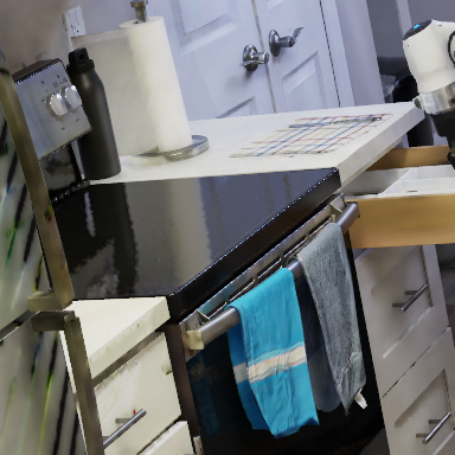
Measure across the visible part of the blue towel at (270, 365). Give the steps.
Actual size: about 27.5 cm
Opposite edges: (257, 285), (282, 436)
Size in pixels = sqrt((282 - 257)^2 + (436 - 285)^2) = 153 px
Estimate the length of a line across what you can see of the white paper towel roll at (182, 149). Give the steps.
Actual size: about 16.2 cm
Opposite edges: (136, 165), (208, 141)
Size in pixels = sqrt((208 - 136)^2 + (165 - 141)^2) = 76 px
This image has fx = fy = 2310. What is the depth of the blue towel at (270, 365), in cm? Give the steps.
Depth = focal length * actual size / size in pixels = 2310 * 27.5 / 153 = 415.2 cm
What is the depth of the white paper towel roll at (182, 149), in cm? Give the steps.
Depth = focal length * actual size / size in pixels = 2310 * 16.2 / 76 = 492.4 cm
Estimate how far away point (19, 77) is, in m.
4.631
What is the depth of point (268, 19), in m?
5.771
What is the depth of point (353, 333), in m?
4.399
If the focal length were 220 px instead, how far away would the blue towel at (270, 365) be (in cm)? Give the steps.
Depth = focal length * actual size / size in pixels = 220 * 27.5 / 153 = 39.5 cm
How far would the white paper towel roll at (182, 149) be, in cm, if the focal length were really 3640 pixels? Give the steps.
Depth = focal length * actual size / size in pixels = 3640 * 16.2 / 76 = 775.9 cm
